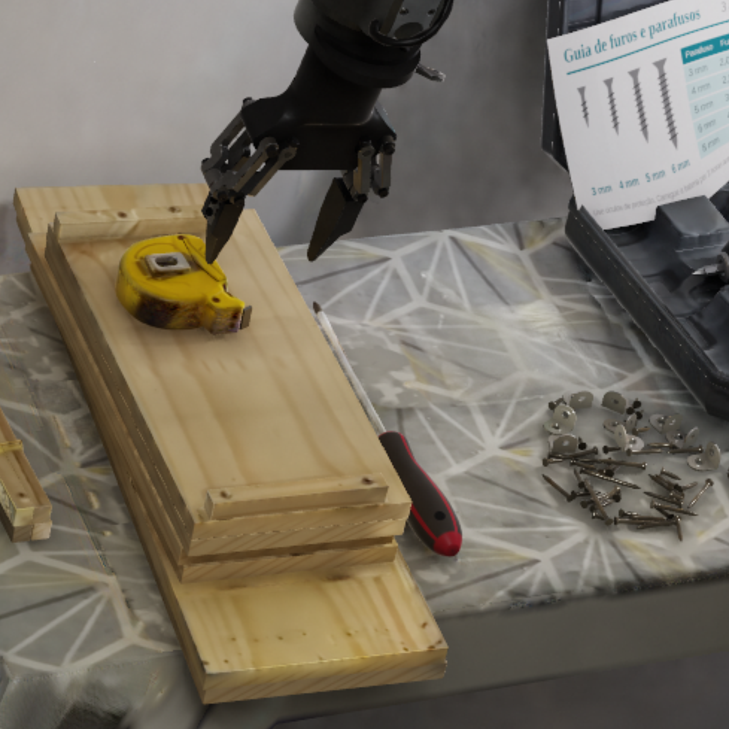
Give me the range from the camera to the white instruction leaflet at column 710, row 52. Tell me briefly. It's roughly 8.7 ft from the lens.
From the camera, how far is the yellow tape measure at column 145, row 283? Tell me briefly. Roughly 7.7 ft from the viewpoint.
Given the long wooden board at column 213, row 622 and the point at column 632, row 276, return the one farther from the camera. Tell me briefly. the point at column 632, row 276
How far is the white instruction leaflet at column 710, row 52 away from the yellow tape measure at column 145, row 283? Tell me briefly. It's about 1.7 ft.
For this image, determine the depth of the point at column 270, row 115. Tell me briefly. Estimated at 7.3 ft.
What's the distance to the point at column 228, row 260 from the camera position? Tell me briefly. About 7.9 ft from the camera.
